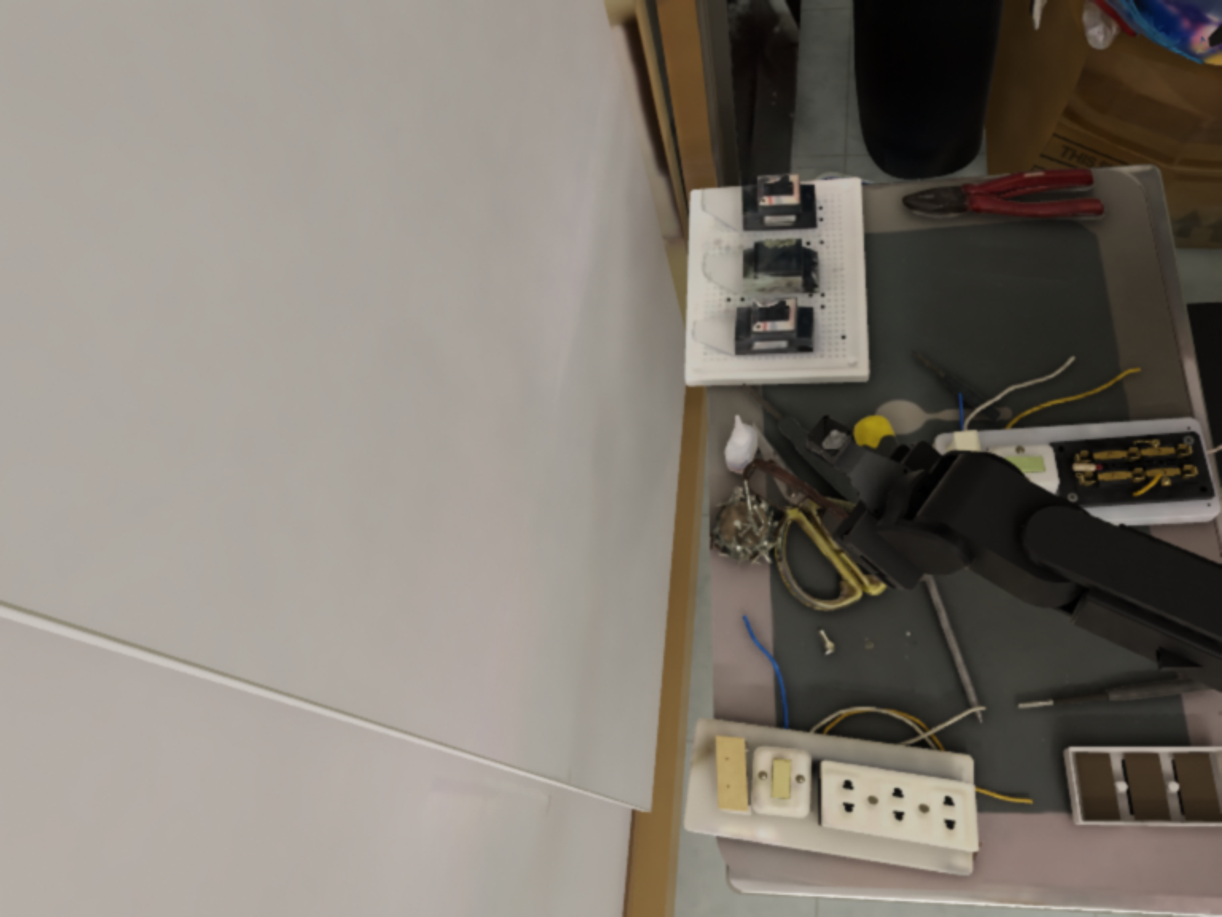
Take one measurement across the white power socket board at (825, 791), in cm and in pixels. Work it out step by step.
Real size ≈ 23.2 cm
Endpoints: (690, 770), (976, 816)
Size in pixels = √((976 - 690)² + (816 - 770)²) = 290 px
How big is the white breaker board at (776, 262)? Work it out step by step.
Real size ≈ 21.6 cm
Endpoints: (776, 175), (776, 383)
Size in pixels = 383 - 175 = 208 px
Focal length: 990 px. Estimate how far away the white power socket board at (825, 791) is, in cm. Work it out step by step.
Distance from the camera = focal length · real size / size in pixels = 990 · 23.2 / 290 = 79.2 cm
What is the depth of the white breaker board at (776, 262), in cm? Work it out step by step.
Distance from the camera = focal length · real size / size in pixels = 990 · 21.6 / 208 = 102.8 cm
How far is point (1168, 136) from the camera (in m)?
1.403
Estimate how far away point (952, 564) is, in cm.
68.8
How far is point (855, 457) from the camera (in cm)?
76.2
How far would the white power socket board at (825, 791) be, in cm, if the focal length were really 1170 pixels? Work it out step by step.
Distance from the camera = focal length · real size / size in pixels = 1170 · 23.2 / 290 = 93.6 cm
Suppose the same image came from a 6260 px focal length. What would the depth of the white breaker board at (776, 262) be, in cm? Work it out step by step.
Distance from the camera = focal length · real size / size in pixels = 6260 · 21.6 / 208 = 650.1 cm
